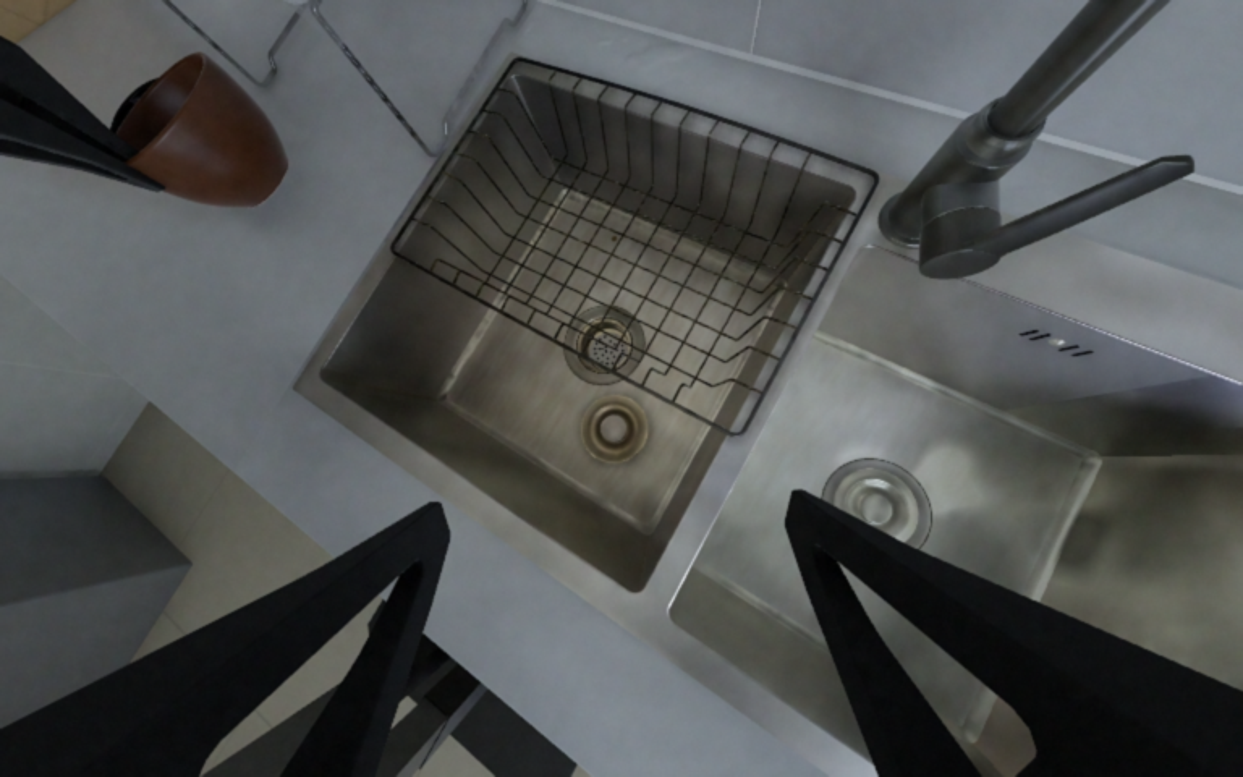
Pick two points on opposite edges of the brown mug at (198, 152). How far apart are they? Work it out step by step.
Physical span ≈ 9.1 cm
Opposite edges: (165, 186), (253, 98)
Span in the image = √((253 - 165)² + (186 - 98)²) = 124 px
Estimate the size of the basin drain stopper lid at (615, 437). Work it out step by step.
Physical span ≈ 8.6 cm
Opposite edges: (615, 394), (615, 462)
Span in the image = 462 - 394 = 68 px
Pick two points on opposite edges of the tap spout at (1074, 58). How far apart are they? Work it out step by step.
Physical span ≈ 2.4 cm
Opposite edges: (1055, 38), (1090, 75)
Span in the image = √((1090 - 1055)² + (75 - 38)²) = 51 px
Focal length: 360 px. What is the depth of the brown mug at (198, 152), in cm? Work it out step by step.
Distance from the camera = focal length × physical span / span in the image = 360 × 9.1 / 124 = 26.4 cm
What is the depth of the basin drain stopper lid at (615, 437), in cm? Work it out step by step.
Distance from the camera = focal length × physical span / span in the image = 360 × 8.6 / 68 = 45.5 cm
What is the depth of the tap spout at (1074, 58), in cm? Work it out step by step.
Distance from the camera = focal length × physical span / span in the image = 360 × 2.4 / 51 = 16.9 cm
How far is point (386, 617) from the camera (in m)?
0.085
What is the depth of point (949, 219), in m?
0.232
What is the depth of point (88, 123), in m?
0.226
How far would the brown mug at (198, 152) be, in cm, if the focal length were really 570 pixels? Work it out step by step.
Distance from the camera = focal length × physical span / span in the image = 570 × 9.1 / 124 = 41.8 cm
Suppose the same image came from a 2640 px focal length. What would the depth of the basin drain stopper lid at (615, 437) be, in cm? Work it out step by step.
Distance from the camera = focal length × physical span / span in the image = 2640 × 8.6 / 68 = 333.9 cm
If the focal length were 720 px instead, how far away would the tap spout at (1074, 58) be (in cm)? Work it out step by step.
Distance from the camera = focal length × physical span / span in the image = 720 × 2.4 / 51 = 33.9 cm
